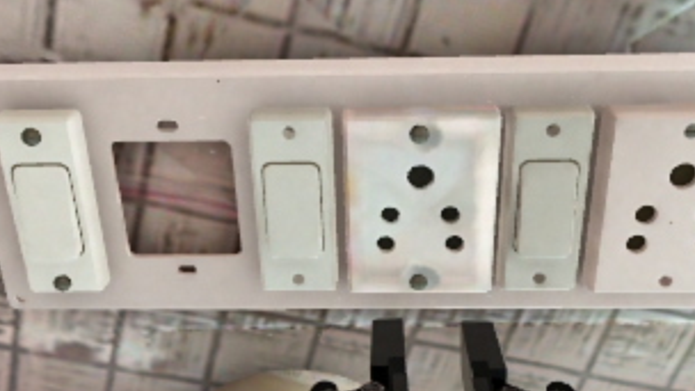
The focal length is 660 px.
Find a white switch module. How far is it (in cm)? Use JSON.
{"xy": [545, 174], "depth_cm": 18.1}
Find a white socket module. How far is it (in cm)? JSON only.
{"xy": [442, 181], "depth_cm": 18.3}
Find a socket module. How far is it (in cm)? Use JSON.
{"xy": [668, 197], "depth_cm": 18.2}
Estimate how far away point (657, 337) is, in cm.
24.0
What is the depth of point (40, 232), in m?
0.189
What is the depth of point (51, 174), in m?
0.185
